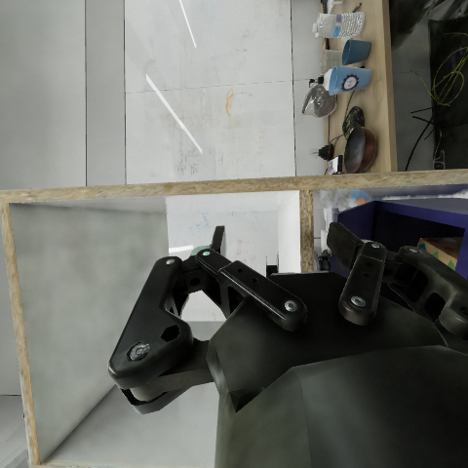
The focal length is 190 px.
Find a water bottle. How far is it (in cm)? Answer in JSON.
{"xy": [331, 25], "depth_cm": 73.9}
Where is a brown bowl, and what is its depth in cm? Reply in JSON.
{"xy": [361, 155], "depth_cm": 77.0}
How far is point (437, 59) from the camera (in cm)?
117.9
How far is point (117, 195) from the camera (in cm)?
17.7
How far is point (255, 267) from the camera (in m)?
1.26
